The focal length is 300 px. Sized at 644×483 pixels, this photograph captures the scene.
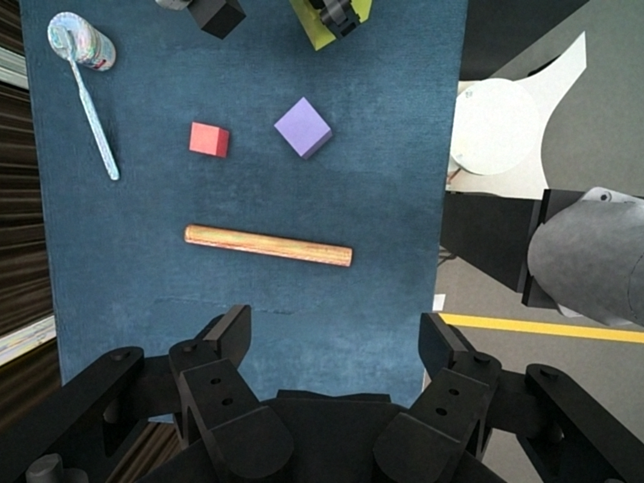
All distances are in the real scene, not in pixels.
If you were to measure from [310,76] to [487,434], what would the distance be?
1.417 feet

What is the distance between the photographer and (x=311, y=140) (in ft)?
1.242

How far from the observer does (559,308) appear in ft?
1.395

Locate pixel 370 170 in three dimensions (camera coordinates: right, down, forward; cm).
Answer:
(6.9, -10.0, 42.8)

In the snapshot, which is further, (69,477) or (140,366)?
(140,366)

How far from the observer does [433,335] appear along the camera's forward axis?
0.407ft

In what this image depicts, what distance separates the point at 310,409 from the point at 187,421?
0.106ft

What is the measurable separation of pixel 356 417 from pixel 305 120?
358mm

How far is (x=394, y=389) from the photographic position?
0.484 m

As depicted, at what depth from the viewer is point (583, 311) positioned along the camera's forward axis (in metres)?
0.375

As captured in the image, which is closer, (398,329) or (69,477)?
(69,477)

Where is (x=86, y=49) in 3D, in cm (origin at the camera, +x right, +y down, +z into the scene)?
(-28.5, -23.2, 38.4)

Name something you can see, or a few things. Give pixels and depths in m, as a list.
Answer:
- lidded jar [107,57]: 0.414 m
- long-handled brush [60,42]: 0.365 m
- pinkish-red cube [215,139]: 0.402 m
- purple cube [298,122]: 0.376 m
- wooden stick [306,250]: 0.429 m

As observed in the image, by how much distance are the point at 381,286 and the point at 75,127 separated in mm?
497

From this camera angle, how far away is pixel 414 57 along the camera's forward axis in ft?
1.305

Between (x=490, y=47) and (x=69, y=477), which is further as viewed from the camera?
(x=490, y=47)

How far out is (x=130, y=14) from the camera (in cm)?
41.7

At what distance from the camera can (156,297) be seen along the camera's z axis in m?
0.487
